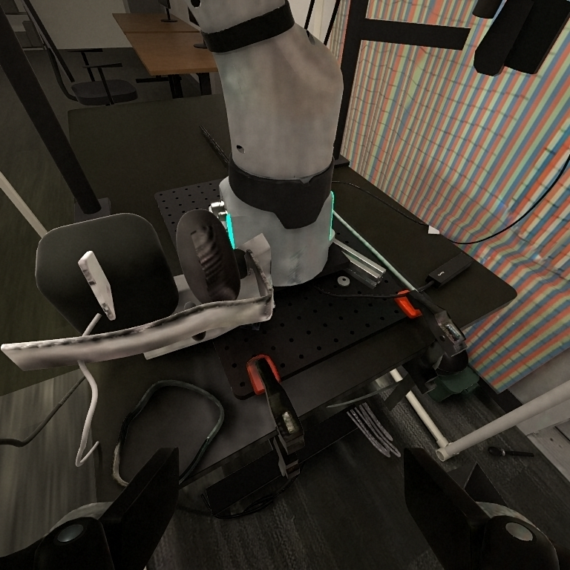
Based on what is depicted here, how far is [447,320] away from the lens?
1.137ft

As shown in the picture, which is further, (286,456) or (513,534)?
(286,456)

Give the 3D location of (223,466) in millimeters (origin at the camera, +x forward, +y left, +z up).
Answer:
(1033, 222, -659)

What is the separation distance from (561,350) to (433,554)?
2.467 feet

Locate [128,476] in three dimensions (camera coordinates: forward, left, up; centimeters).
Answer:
(27.0, 14.9, -18.1)

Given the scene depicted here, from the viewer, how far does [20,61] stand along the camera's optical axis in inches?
14.19

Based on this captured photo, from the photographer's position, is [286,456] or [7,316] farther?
[7,316]

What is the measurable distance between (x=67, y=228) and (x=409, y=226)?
1.732 feet

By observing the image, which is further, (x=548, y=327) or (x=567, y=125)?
(x=548, y=327)

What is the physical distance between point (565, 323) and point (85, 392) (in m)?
1.72

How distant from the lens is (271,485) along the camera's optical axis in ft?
3.29

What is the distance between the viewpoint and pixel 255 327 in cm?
36.4

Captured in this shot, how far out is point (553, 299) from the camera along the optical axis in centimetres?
84.8

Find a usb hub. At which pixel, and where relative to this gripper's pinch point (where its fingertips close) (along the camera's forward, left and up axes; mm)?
(450, 268), offset (334, -262, 97)

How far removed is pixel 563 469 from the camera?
42.13 inches

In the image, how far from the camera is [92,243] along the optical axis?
217 millimetres

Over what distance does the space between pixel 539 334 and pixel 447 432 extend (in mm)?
521

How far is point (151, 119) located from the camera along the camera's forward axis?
0.86 meters
